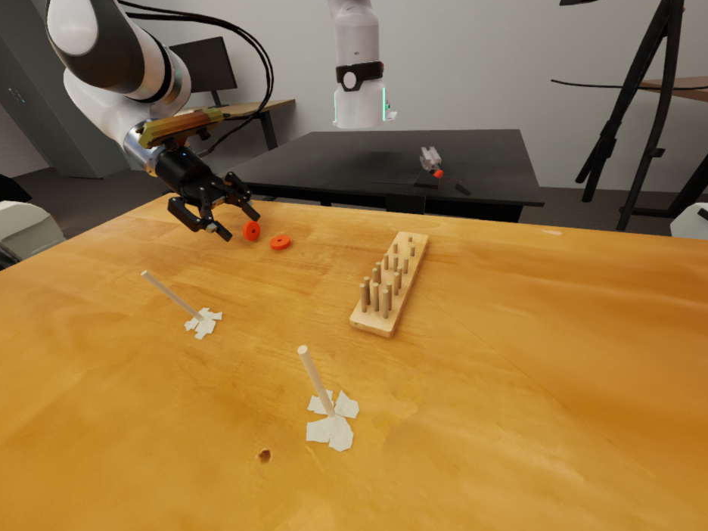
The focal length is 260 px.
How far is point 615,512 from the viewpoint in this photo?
0.577 ft

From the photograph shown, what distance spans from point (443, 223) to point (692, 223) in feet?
2.370

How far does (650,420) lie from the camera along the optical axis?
0.215 metres

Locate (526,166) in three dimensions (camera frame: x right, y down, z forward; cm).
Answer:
(44.7, -26.0, 68.0)

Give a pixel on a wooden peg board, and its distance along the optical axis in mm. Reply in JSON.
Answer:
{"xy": [389, 299], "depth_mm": 299}

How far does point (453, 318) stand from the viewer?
309mm

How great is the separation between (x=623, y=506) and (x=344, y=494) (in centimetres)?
18.7

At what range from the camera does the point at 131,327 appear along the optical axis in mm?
336

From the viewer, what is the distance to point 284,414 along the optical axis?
0.780 feet

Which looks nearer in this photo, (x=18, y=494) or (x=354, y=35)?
(x=18, y=494)

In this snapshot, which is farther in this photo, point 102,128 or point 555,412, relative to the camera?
point 102,128

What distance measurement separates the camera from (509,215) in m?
0.566

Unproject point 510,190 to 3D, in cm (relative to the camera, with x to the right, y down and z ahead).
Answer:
(34.3, -16.7, 57.5)

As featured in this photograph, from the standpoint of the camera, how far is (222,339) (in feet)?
1.019

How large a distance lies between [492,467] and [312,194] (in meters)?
0.690

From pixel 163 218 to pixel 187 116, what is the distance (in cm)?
32.1

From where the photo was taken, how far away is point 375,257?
1.365ft

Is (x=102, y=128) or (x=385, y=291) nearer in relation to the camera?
(x=385, y=291)
